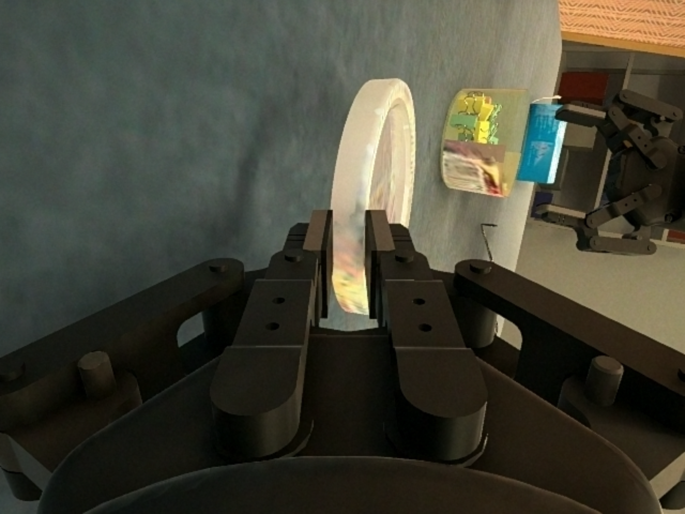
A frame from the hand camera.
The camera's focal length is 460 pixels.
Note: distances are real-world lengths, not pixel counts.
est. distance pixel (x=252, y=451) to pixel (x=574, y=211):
42 cm
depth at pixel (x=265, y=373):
7 cm
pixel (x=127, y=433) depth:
7 cm
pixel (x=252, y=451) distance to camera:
6 cm
